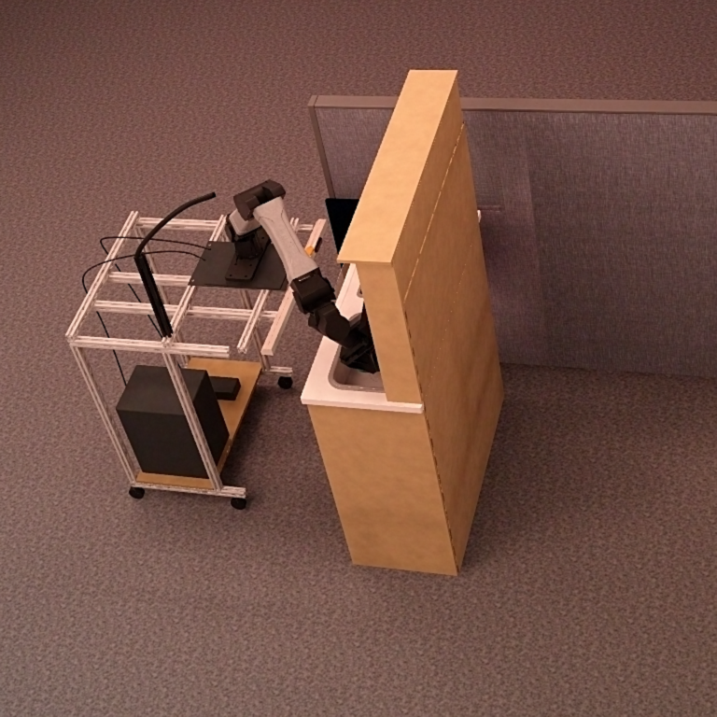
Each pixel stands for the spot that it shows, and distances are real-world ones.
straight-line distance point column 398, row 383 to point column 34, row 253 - 2.1 m
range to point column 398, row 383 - 3.2 m
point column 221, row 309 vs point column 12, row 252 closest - point column 221, row 309
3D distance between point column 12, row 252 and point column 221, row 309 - 1.6 m
